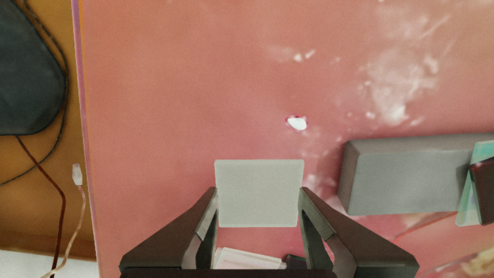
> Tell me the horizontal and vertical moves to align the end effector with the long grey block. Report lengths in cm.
9.6 centimetres to the right, then 0.8 centimetres up
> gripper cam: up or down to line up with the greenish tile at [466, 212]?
down
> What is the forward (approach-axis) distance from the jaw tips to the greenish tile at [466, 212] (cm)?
0.9 centimetres
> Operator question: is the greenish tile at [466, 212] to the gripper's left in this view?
no
